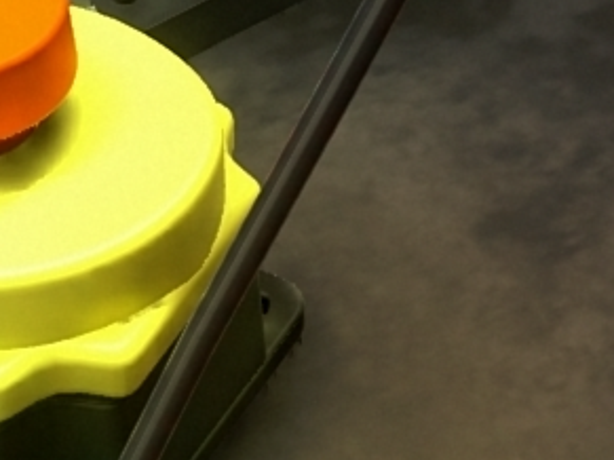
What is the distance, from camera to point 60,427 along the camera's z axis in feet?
1.456

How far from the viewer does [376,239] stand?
0.524 metres

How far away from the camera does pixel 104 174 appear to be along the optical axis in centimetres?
43.9

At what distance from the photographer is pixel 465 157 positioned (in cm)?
54.2

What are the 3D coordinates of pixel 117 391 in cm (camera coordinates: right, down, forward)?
(-3.2, 2.7, 43.6)

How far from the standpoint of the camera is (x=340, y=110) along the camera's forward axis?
314mm

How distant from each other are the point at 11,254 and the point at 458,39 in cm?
17.1

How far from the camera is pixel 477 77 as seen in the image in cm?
56.1

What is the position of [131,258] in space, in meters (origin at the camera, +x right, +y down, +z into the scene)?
(-0.029, 0.005, 0.430)

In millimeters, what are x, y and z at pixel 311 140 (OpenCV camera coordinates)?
(1, -11, 315)

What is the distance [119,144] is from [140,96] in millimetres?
13

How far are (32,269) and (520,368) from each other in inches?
4.51

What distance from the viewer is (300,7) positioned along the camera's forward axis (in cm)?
57.9

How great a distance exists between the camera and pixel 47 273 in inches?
16.71

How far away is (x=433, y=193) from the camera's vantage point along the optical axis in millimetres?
534

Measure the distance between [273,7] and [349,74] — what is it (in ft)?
0.873

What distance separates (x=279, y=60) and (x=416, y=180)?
49 mm

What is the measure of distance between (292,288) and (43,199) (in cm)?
8.4
